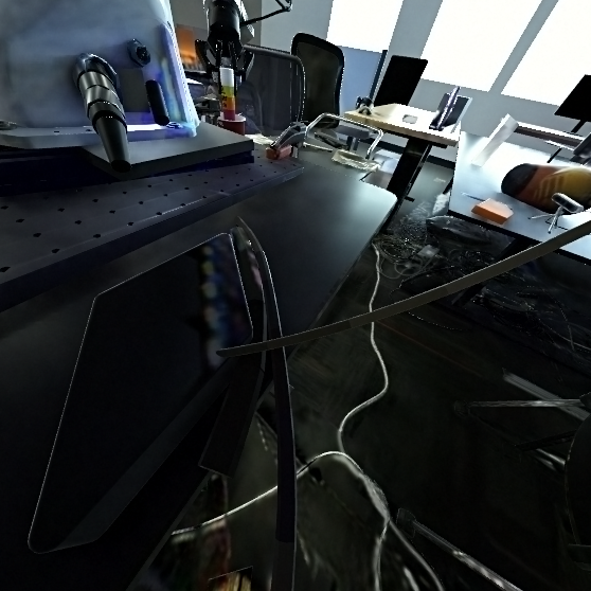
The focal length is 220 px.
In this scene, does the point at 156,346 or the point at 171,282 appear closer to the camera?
the point at 156,346

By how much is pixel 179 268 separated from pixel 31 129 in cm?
19.1

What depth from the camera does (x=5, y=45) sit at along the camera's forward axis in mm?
142

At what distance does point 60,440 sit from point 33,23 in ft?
0.914

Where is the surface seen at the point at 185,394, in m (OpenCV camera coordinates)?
(-0.045, 0.039, 0.089)

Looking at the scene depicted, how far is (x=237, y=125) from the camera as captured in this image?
570 millimetres

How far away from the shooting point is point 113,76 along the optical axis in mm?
178

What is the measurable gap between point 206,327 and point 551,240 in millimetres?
137

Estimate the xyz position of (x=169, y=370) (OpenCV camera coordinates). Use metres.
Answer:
(-0.054, 0.031, 0.094)

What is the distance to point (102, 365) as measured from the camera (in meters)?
0.090

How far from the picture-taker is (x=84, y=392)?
83 millimetres

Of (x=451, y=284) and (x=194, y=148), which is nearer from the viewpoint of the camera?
(x=451, y=284)

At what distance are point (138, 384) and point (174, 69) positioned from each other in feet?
0.982

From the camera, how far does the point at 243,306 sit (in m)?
0.122

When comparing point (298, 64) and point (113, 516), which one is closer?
point (113, 516)

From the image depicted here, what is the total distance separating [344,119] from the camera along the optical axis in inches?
34.27

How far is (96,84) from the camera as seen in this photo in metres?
0.160

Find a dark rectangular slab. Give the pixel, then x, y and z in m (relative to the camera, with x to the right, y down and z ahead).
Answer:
(146, 372), at (-0.063, 0.031, 0.092)
